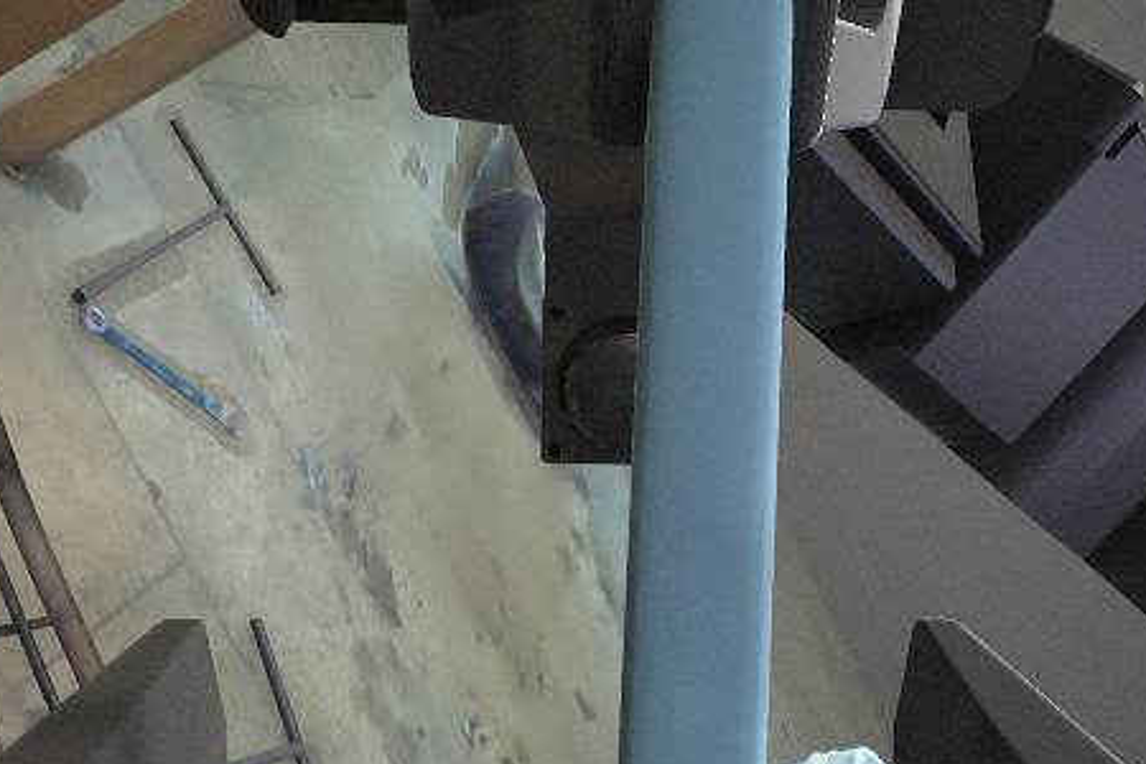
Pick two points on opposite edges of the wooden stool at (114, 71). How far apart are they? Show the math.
Actual size ~ 3.5 cm
Edge pixels: (104, 53), (134, 104)
Apparent size = sqrt((134 - 104)**2 + (104 - 53)**2) = 59 px
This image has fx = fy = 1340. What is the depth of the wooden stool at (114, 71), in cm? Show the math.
Distance = focal length * actual size / apparent size = 1340 * 3.5 / 59 = 79.5 cm
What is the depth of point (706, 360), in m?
0.082
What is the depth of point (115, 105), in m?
0.839
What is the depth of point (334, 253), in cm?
132.6
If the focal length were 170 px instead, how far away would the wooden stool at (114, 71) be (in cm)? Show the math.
Distance = focal length * actual size / apparent size = 170 * 3.5 / 59 = 10.1 cm
